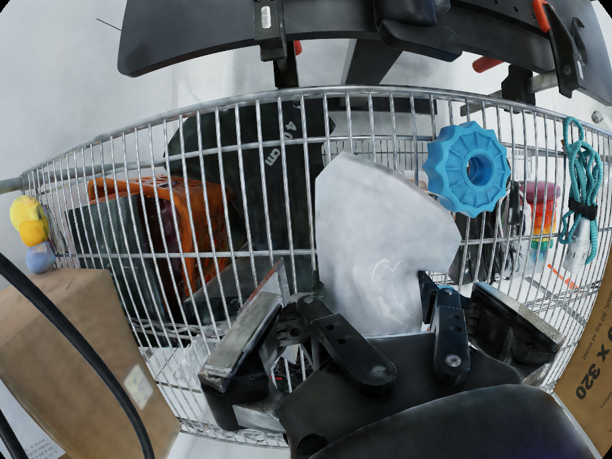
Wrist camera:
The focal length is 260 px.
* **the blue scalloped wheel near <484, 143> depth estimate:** 17 centimetres.
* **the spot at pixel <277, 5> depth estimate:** 12 centimetres.
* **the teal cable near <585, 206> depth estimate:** 17 centimetres.
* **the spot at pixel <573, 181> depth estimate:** 18 centimetres.
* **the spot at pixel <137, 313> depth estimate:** 28 centimetres.
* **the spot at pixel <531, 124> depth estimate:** 77 centimetres.
